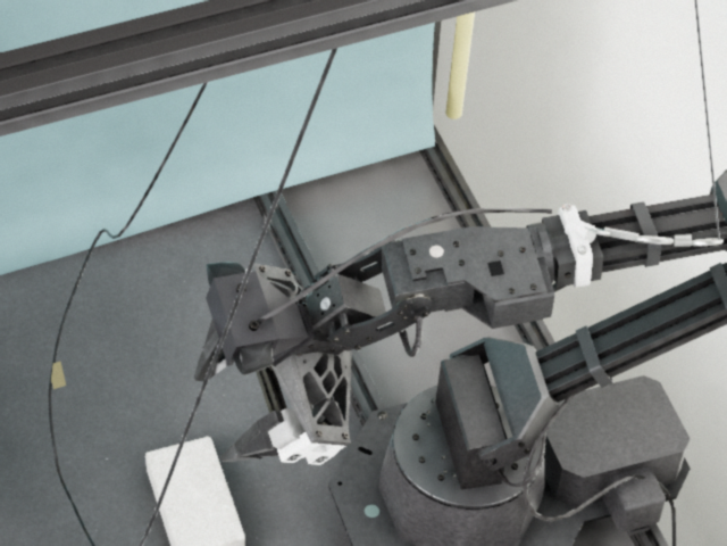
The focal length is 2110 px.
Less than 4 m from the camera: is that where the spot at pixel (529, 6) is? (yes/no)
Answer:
Yes.
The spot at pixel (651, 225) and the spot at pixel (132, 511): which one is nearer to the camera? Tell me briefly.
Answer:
The spot at pixel (651, 225) is closer.
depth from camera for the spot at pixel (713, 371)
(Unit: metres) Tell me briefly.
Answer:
Maybe 2.14 m.
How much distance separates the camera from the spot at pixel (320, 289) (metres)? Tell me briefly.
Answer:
1.53 m.
